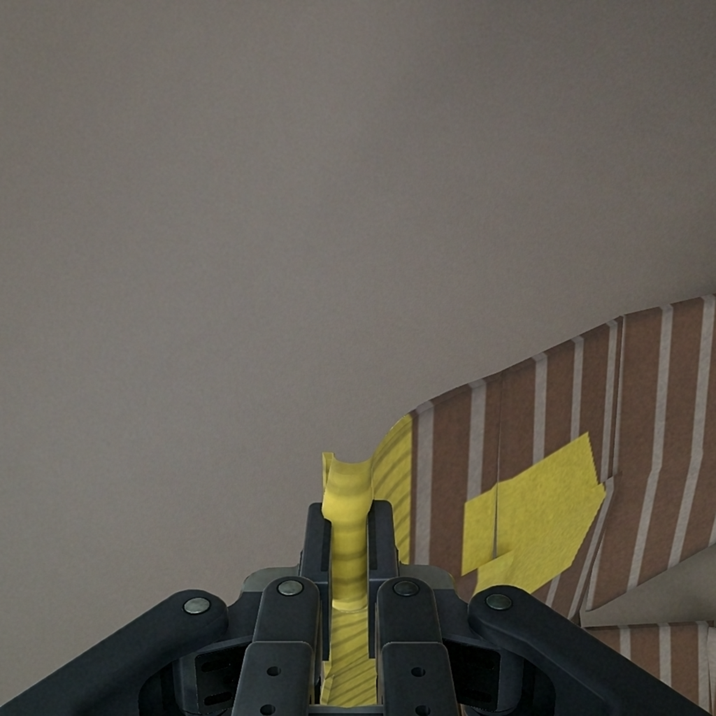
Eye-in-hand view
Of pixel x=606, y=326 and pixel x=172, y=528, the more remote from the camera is pixel x=172, y=528.
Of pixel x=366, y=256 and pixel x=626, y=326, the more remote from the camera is pixel x=366, y=256.
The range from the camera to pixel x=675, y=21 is 34.8 cm.
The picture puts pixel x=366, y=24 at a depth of 38.2 cm.
